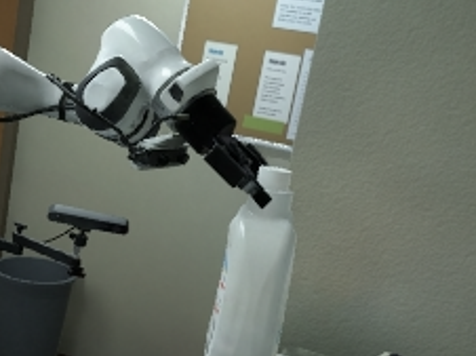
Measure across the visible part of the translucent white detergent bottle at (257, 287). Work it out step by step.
Real span: about 9.6 cm
Edges: (219, 280), (288, 294)
Span in pixels = sqrt((288 - 219)^2 + (294 - 280)^2) = 70 px
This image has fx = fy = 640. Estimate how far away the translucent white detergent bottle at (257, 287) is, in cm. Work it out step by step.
Distance = focal length * real span / span in pixels = 640 * 9.6 / 70 = 87.8 cm
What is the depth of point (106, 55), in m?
0.941
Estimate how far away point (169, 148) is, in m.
0.954
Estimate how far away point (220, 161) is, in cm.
86.2
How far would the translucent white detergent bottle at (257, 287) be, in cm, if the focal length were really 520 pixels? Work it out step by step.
Distance = focal length * real span / span in pixels = 520 * 9.6 / 70 = 71.3 cm
